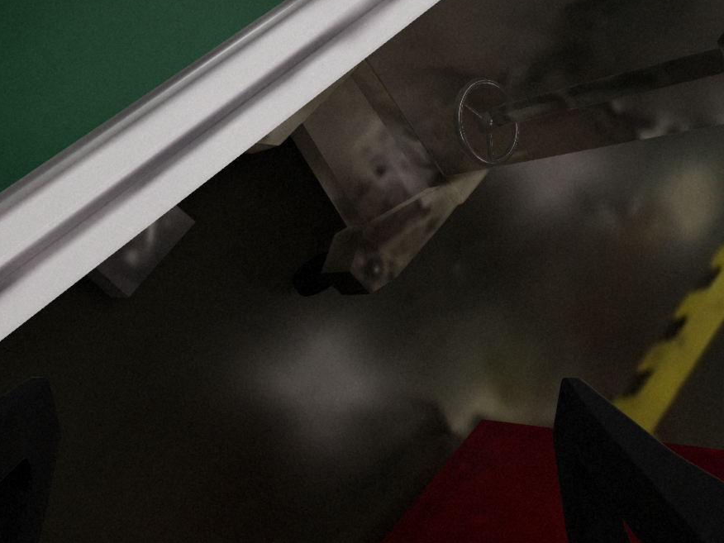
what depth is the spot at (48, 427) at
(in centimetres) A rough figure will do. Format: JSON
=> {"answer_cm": 15}
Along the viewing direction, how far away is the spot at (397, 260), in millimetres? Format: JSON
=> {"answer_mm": 1326}
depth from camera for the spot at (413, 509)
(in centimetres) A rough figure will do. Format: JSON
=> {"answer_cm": 145}
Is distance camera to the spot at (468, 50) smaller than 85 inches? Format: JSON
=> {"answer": true}
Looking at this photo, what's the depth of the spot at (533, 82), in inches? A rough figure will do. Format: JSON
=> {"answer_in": 44}
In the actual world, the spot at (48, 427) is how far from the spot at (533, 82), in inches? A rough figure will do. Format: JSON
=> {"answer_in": 41}
